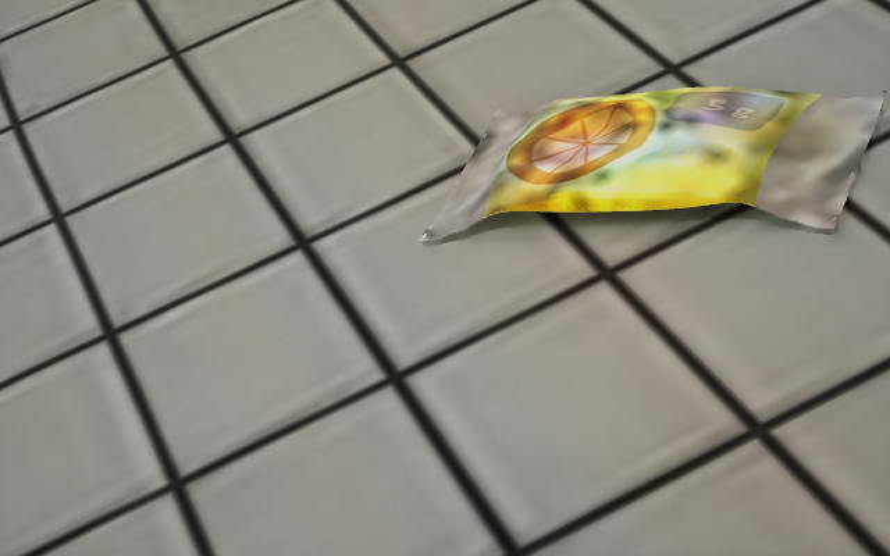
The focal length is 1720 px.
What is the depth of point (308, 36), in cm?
37.5
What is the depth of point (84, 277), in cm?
32.2
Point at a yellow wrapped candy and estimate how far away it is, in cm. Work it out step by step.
Pixel: (545, 161)
Edges: (464, 167), (862, 155)
Size in the image = sqrt((862 - 464)**2 + (167 - 155)**2) = 398 px
Physical size ~ 7.1 cm
Distance = focal length * physical size / size in the image = 1720 * 7.1 / 398 = 30.7 cm
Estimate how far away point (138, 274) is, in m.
0.32
